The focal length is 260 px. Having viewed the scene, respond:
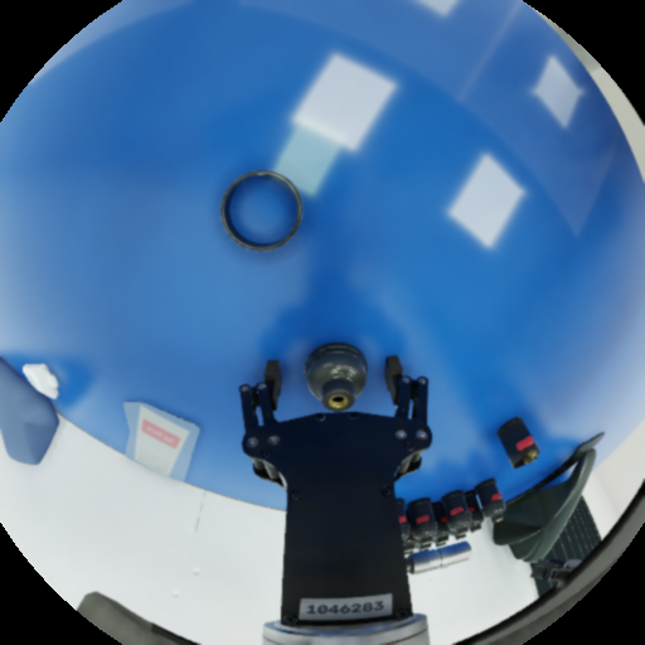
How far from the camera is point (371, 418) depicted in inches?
4.76

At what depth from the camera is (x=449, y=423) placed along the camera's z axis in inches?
8.37

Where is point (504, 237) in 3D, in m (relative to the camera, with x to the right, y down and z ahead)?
(0.110, -0.051, 0.125)

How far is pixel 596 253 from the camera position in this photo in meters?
0.123

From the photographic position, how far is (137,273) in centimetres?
13.6

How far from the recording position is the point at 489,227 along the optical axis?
4.84 inches

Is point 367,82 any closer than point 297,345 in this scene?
Yes

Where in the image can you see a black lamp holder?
[423,513]

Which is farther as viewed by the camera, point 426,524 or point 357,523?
point 426,524

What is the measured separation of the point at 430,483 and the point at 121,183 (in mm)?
435

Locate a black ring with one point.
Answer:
(245, 243)

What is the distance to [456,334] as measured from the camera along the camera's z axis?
0.161m

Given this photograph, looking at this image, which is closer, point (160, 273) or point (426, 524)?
point (160, 273)

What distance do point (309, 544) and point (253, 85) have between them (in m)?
0.197

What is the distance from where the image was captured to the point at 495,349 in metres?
0.168

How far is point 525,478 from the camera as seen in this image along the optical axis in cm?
34.4

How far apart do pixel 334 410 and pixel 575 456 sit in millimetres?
643

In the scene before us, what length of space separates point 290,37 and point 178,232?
0.122 meters

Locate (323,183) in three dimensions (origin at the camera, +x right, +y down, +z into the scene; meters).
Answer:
(0.000, -0.068, 0.115)
